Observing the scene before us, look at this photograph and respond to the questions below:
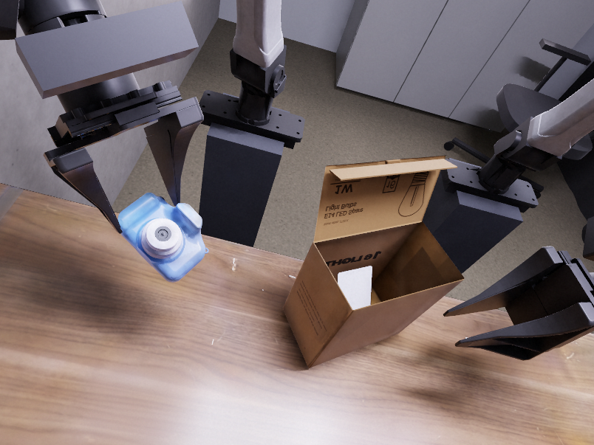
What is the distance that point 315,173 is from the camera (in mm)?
2041

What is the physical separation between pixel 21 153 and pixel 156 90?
2.698ft

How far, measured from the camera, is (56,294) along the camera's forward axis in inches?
17.55

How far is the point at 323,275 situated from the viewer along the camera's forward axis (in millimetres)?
397

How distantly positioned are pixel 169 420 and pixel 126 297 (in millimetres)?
158

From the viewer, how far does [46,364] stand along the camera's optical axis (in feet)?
1.302

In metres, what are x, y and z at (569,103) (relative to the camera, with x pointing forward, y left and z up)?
(0.620, -0.417, 0.181)

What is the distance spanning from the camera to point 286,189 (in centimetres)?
191.2

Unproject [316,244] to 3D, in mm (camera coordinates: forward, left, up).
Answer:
(418, -21, -25)

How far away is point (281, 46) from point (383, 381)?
20.00 inches

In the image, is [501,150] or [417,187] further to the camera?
[501,150]

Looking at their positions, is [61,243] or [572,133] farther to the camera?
[572,133]

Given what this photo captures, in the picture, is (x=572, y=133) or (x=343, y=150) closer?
(x=572, y=133)

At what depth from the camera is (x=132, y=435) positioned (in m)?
0.378

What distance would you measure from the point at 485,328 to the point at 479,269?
147.0 cm

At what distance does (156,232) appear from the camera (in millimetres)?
333

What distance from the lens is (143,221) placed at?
1.161 feet
